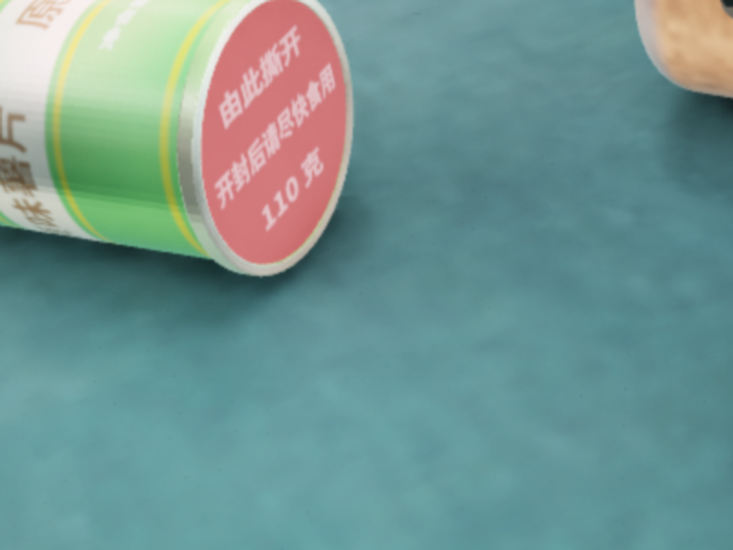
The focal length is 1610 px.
Question: I'd like the distance from the camera to the spot at pixel (588, 94). I need it in cm. Roughly is fine. Answer in a sentence.
Answer: From the viewpoint of this photo, the spot at pixel (588, 94) is 46 centimeters away.

Question: From this vantage point, how far off is the spot at pixel (26, 442), in cm? Roughly is fine. Answer in a sentence.
Answer: Relative to the camera, the spot at pixel (26, 442) sits at a depth of 39 centimeters.

Question: Is the spot at pixel (678, 135) in front of the spot at pixel (226, 440), as seen from the camera?
Answer: Nope

Question: How far is the spot at pixel (239, 411) located from the spot at pixel (26, 442), in cm? Roughly is fine. Reply in plain English.
Answer: Straight-line distance, the spot at pixel (239, 411) to the spot at pixel (26, 442): 5 centimeters.

Question: Camera-to-spot at pixel (46, 32) range, in cm? Roughly is fine. Answer in a sentence.
Answer: The z-distance from the camera to the spot at pixel (46, 32) is 41 centimeters.

Question: The spot at pixel (263, 142) is how far from the camera, in cm? Roughly is fine. Answer in a sentence.
Answer: From where the picture was taken, the spot at pixel (263, 142) is about 40 centimeters away.

